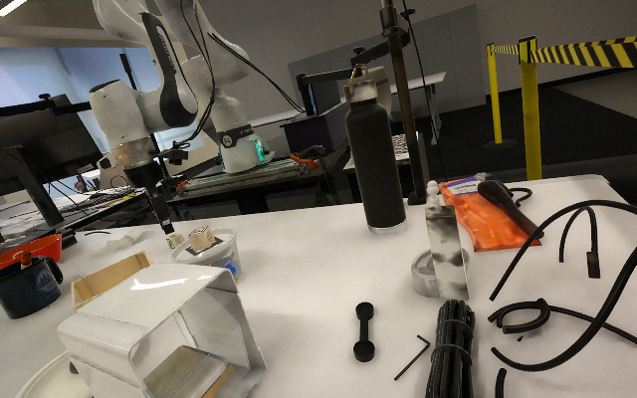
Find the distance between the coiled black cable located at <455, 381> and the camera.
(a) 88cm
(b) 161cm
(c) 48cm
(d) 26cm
(d)
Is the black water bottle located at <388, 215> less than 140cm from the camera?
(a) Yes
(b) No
(a)
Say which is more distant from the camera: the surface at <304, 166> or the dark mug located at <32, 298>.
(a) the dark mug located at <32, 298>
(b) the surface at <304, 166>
(b)
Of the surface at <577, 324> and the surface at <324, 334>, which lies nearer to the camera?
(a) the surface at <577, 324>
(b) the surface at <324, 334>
(a)
